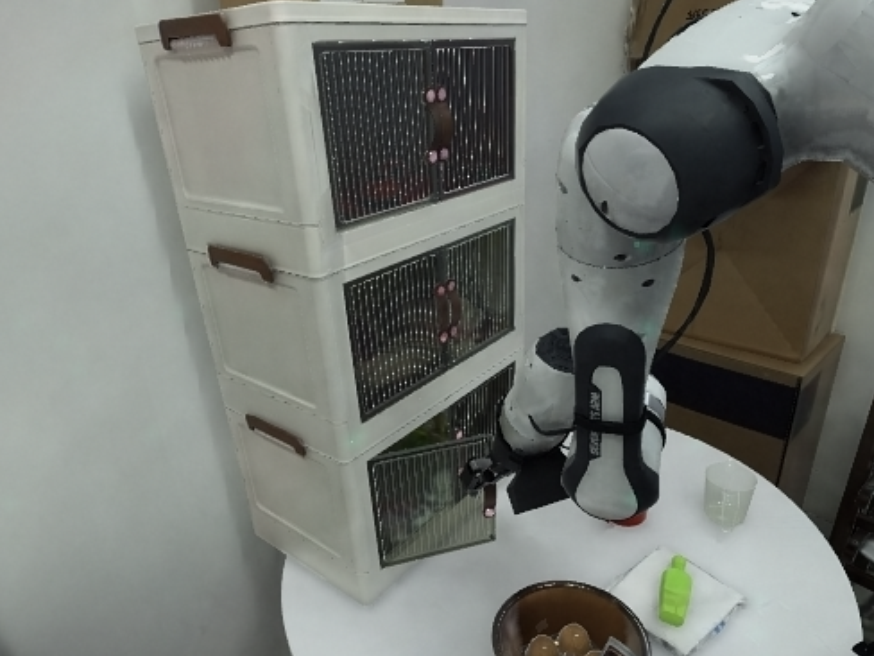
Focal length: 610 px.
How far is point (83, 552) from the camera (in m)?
1.001
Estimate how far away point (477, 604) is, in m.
0.943
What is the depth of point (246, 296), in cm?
84.1
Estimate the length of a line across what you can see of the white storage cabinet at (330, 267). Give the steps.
Actual size: about 78.5 cm
Endpoints: (328, 582), (332, 25)
Size in the image = sqrt((332 - 328)^2 + (582 - 25)^2) = 557 px
